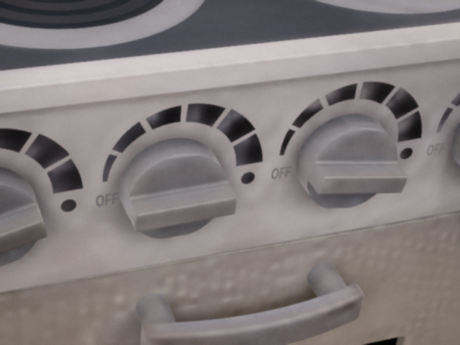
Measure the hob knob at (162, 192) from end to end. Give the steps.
Physical size ≈ 3.8 cm
Edge pixels: (125, 209), (221, 166)
Size in pixels = sqrt((221 - 125)^2 + (209 - 166)^2) = 105 px
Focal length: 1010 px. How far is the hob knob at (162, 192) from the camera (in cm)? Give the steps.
Depth = focal length * physical size / size in pixels = 1010 * 3.8 / 105 = 36.6 cm
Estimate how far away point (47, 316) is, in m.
0.41
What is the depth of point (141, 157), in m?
0.36
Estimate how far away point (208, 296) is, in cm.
43.1
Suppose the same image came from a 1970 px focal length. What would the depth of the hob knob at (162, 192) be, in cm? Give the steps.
Depth = focal length * physical size / size in pixels = 1970 * 3.8 / 105 = 71.3 cm
